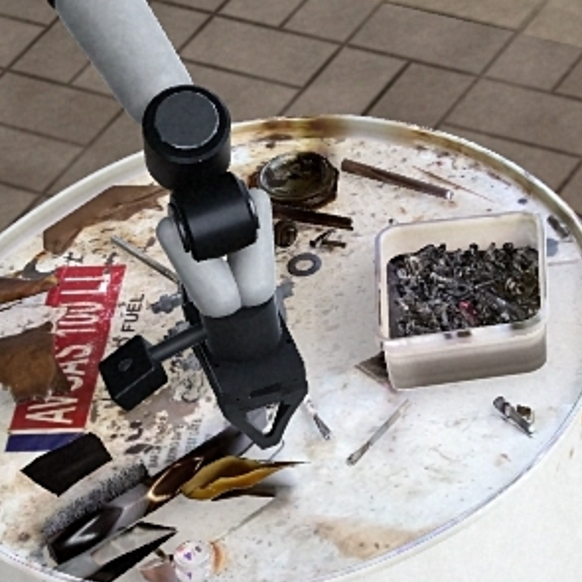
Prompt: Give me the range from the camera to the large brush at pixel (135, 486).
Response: I'd say 245 cm.

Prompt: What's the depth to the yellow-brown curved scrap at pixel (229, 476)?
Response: The depth is 243 cm.

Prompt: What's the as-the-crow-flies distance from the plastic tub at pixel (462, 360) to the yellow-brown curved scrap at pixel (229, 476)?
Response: 21 cm

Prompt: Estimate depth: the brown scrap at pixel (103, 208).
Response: 275 cm.

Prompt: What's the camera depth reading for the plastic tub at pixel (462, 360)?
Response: Roughly 249 cm.

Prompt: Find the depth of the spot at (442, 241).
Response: 259 cm or so.

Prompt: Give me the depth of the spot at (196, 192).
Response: 226 cm from the camera.

